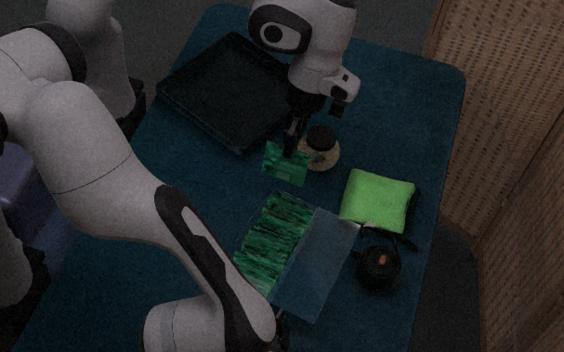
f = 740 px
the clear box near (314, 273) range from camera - 1.4 m
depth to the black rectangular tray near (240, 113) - 1.7 m
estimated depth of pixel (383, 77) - 1.9 m
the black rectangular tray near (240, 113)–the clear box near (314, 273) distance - 0.5 m
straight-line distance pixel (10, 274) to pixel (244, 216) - 0.5 m
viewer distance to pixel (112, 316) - 1.4 m
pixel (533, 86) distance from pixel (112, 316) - 1.2 m
